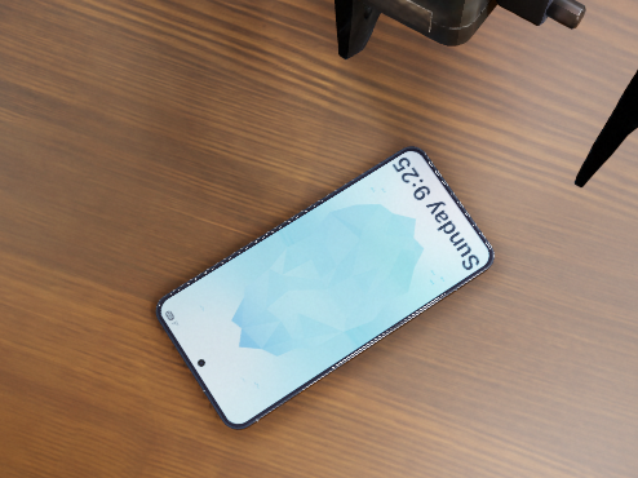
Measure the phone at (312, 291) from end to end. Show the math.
Real span ≈ 14.7 cm
Edges: (191, 371), (457, 196)
Apparent span = √((457 − 191)² + (371 − 196)²) = 318 px
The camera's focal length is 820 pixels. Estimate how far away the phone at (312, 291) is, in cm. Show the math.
Distance from the camera = focal length × real span / apparent span = 820 × 14.7 / 318 = 37.9 cm
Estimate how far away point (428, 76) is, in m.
0.408
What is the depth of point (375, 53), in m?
0.410
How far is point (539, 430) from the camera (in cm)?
37.1
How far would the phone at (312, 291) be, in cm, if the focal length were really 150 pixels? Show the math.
Distance from the camera = focal length × real span / apparent span = 150 × 14.7 / 318 = 6.9 cm
